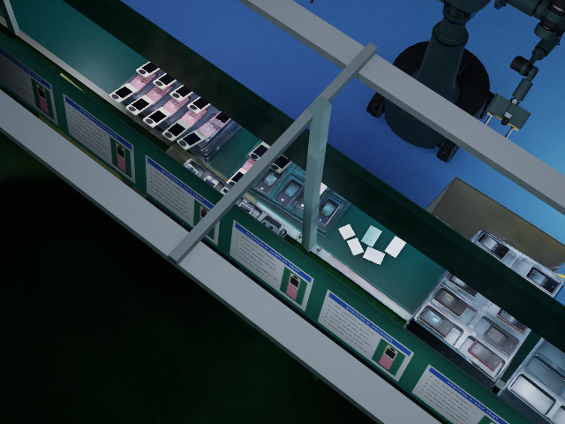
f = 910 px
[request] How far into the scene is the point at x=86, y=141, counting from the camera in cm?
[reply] Approx. 295 cm.
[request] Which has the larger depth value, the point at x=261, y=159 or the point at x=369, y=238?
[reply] The point at x=369, y=238.
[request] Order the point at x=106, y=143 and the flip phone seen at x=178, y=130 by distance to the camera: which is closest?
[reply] The point at x=106, y=143.
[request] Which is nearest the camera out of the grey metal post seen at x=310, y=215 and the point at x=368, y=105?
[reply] The grey metal post seen at x=310, y=215.
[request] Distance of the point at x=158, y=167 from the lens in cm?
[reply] Approx. 273 cm.
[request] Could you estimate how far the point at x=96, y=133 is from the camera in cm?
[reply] Approx. 286 cm.
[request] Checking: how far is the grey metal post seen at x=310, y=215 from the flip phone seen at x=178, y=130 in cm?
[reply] Approx. 67 cm.
